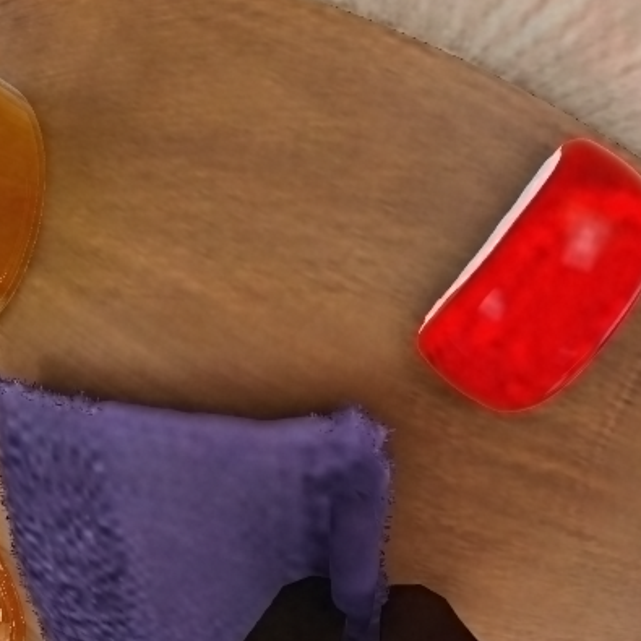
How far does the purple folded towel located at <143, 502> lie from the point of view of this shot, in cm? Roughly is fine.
approximately 10 cm
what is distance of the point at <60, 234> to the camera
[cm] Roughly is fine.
approximately 11 cm
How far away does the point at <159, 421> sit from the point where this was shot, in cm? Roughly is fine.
approximately 9 cm
